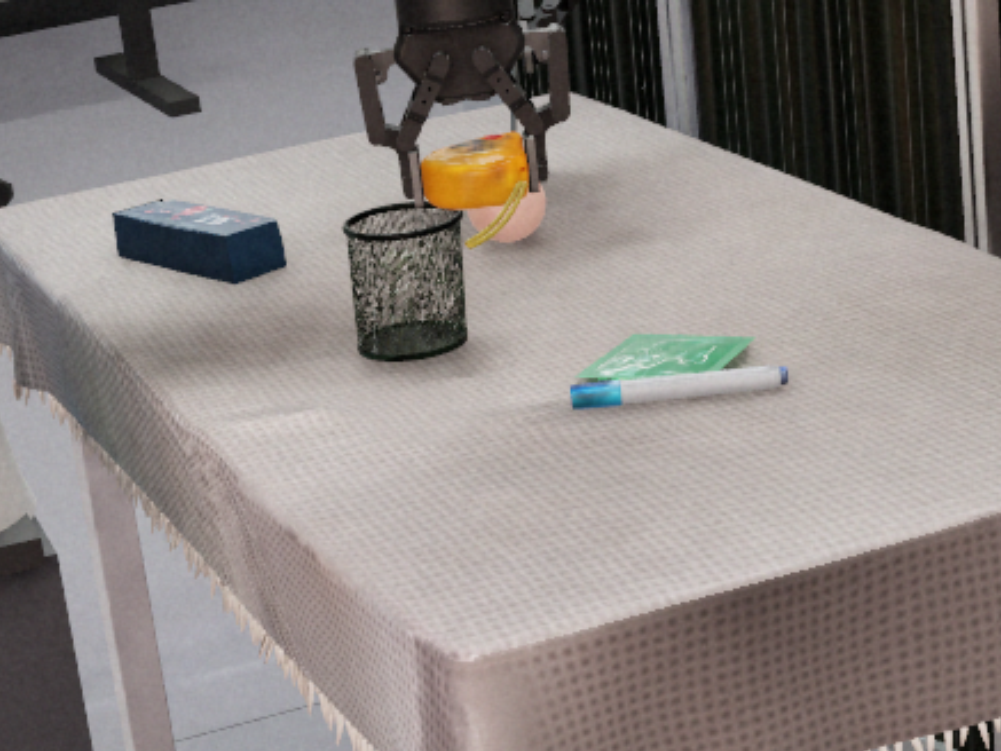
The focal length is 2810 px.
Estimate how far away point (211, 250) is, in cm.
221.6
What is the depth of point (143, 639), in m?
2.616
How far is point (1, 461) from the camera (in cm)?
171.7
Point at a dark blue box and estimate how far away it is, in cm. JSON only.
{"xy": [243, 236], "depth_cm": 220.5}
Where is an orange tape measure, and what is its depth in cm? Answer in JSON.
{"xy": [470, 163], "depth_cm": 180.0}
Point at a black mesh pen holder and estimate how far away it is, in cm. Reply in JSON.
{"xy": [399, 335], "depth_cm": 196.5}
